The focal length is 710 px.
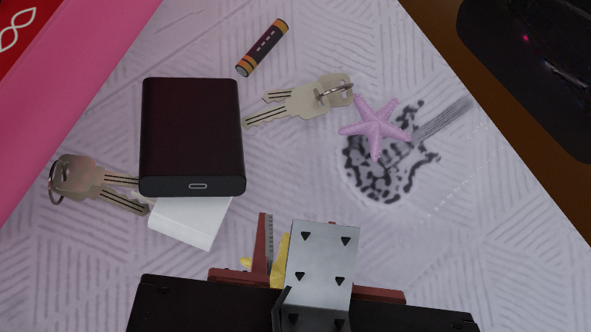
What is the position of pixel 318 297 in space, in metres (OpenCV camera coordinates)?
(0.009, 0.052, 0.279)

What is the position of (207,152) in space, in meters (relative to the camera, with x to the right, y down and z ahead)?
(-0.047, -0.007, 0.380)

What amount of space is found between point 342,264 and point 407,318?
0.120 ft

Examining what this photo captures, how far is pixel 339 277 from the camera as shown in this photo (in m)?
0.279

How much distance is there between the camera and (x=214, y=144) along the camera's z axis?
385 millimetres

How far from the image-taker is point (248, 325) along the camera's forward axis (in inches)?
10.48

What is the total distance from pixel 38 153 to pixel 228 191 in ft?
0.348

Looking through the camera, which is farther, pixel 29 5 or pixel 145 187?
pixel 29 5

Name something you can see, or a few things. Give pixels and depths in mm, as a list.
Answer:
- purple starfish (371,127): 438 mm
- battery (278,31): 445 mm
- black power bank (194,134): 388 mm

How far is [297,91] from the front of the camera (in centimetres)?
43.9

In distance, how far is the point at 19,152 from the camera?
0.359m

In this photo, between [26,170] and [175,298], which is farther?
[26,170]

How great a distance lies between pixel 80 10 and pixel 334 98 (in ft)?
0.549

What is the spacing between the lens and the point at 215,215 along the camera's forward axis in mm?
389

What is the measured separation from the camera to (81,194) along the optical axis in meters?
0.399

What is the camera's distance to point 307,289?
10.95 inches

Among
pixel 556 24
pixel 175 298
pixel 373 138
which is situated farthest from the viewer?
pixel 556 24

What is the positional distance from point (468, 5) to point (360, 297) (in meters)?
0.864
